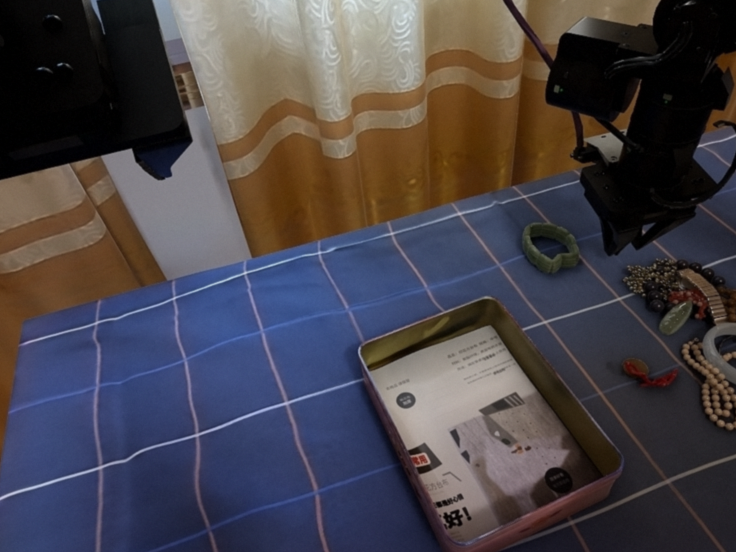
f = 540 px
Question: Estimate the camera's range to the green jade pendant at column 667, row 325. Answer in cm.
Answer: 54.5 cm

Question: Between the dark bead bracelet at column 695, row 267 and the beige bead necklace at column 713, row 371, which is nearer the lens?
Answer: the beige bead necklace

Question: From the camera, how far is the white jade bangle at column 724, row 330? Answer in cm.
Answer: 52.6 cm

